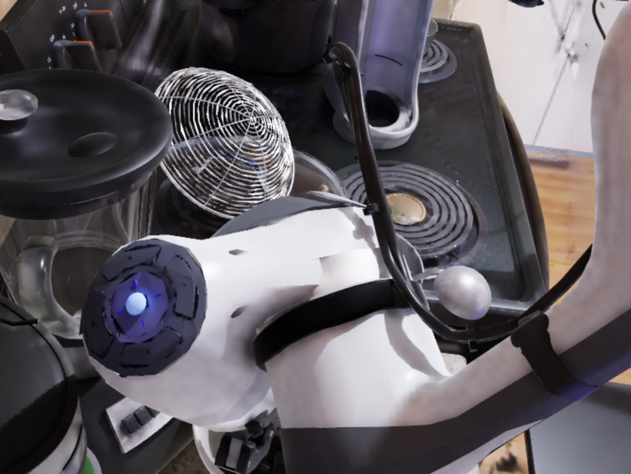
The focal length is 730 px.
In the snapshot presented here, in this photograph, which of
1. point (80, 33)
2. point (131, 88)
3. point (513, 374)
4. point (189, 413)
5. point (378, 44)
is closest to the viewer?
point (513, 374)

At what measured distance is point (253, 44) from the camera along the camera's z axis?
1143mm

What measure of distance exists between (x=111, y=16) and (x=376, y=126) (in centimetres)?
46.8

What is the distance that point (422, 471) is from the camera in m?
0.342

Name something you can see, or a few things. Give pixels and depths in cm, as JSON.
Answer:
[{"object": "wire skimmer strainer", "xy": [191, 71], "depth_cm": 67.0}, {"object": "steel ladle", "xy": [467, 283], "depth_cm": 66.5}]

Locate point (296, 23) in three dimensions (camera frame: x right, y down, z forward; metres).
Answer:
(-0.030, -0.331, 1.129)

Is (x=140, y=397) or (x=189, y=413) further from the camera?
(x=189, y=413)

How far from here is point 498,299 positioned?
86.8cm

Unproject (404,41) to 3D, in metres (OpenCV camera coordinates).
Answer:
(0.134, -0.292, 1.087)

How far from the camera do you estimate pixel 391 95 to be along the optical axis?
1132mm

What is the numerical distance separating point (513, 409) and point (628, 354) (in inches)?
2.13

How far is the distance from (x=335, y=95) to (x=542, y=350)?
34.25 inches

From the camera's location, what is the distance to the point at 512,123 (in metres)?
1.270

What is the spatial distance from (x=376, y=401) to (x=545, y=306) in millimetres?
95

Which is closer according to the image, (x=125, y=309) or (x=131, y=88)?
(x=125, y=309)

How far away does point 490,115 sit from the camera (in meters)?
1.177

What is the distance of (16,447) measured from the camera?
1.293ft

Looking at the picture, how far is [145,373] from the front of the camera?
1.142ft
